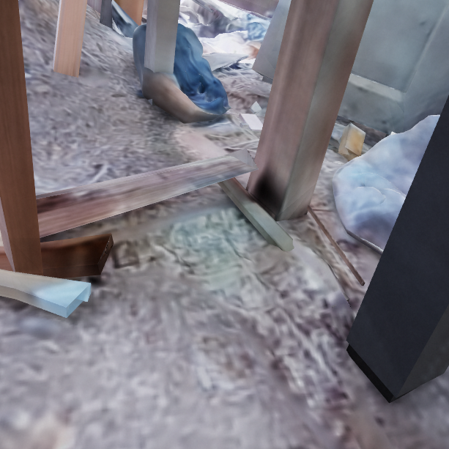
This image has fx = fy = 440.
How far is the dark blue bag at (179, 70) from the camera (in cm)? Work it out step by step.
Real size: about 13.0 cm
Edge pixels: (141, 90), (204, 58)
Size in pixels = sqrt((204 - 141)^2 + (90 - 58)^2) = 71 px
Depth = focal length * real size / size in pixels = 440 * 13.0 / 71 = 80.6 cm
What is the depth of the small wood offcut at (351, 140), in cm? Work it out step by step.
Real size: about 5.6 cm
Edge pixels: (347, 159), (355, 126)
Size in pixels = sqrt((355 - 347)^2 + (159 - 126)^2) = 34 px
Depth = focal length * real size / size in pixels = 440 * 5.6 / 34 = 72.5 cm
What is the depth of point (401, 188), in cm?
56.2
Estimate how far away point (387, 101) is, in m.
0.69
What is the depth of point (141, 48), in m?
0.78
